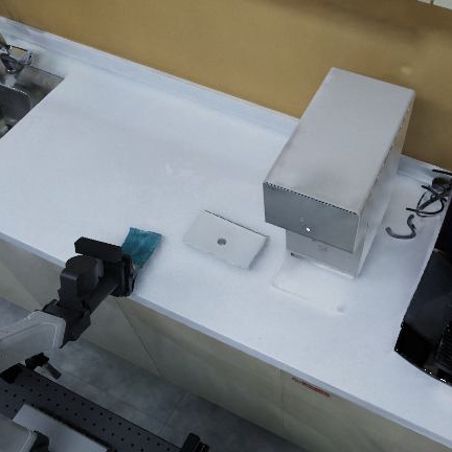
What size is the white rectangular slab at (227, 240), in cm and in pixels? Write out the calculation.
Physical size ≈ 18.1 cm
Endpoints: (192, 224), (257, 254)
Apparent size = √((257 − 192)² + (254 − 224)²) = 72 px
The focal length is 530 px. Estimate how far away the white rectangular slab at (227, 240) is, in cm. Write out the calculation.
Distance = focal length × physical size ÷ apparent size = 530 × 18.1 ÷ 72 = 133.2 cm
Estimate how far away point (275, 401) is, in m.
1.46
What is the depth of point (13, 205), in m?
1.35
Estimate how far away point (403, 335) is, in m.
1.12
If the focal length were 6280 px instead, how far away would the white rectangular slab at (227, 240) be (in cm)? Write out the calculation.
Distance = focal length × physical size ÷ apparent size = 6280 × 18.1 ÷ 72 = 1578.7 cm
